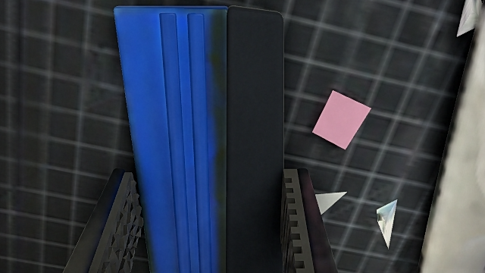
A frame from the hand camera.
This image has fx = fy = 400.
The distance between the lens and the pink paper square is 11.3 centimeters.
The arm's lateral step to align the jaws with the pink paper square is 3.8 centimeters to the right.
